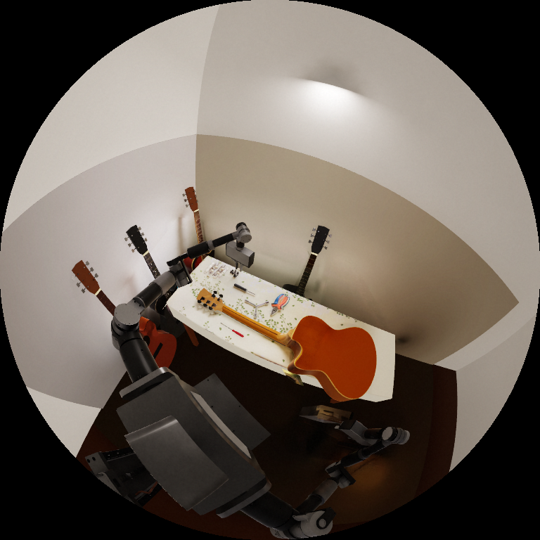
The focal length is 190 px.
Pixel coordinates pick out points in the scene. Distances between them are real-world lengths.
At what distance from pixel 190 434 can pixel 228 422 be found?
74.2 cm

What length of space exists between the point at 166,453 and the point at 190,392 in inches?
10.95

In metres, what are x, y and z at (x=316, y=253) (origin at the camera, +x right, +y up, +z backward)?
(0.285, 0.102, -1.126)

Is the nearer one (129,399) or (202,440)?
(202,440)

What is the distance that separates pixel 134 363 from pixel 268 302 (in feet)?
2.460

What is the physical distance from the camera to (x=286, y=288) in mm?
1329

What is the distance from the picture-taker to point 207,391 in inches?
34.34

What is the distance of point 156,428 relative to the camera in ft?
0.406

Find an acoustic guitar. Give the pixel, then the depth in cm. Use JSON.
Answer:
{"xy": [193, 200], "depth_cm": 117.1}

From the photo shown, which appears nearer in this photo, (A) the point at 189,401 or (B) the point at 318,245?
(A) the point at 189,401

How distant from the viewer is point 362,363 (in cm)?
74.4

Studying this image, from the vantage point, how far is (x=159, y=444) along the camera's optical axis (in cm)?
10.9

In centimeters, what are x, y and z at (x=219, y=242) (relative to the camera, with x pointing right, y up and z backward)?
(-22.1, 11.7, -78.1)

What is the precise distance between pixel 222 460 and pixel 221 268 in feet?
3.275

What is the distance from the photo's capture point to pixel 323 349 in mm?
771

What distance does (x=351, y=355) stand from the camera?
76.9cm

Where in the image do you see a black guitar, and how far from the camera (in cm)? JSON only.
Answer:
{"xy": [318, 246], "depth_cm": 111.0}

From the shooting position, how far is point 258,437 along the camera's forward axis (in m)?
0.737

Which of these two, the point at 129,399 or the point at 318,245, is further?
the point at 318,245
